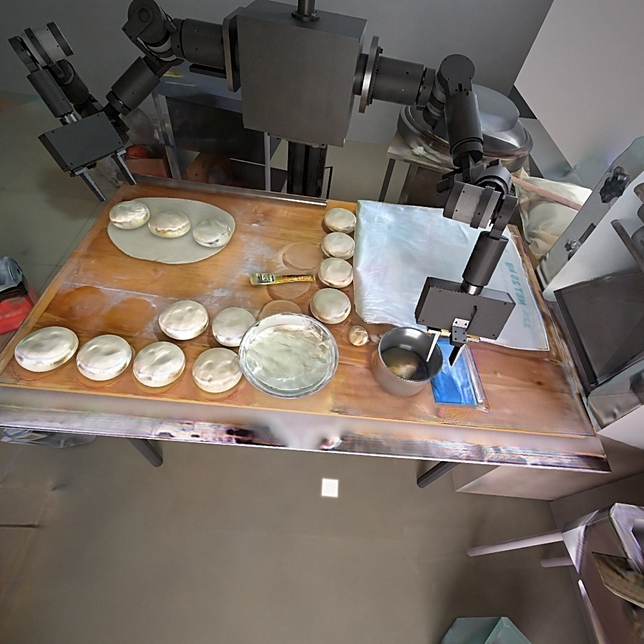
Depth to the steel flour bowl at (295, 355), please. Answer: 0.768 m
Tell me if the metal container at (408, 368) is beyond 1 m from the camera. Write 1 for yes and 0 for no. Answer: 0
Checking: how far is the spot at pixel (290, 120) from my camera right now? Answer: 0.959 m
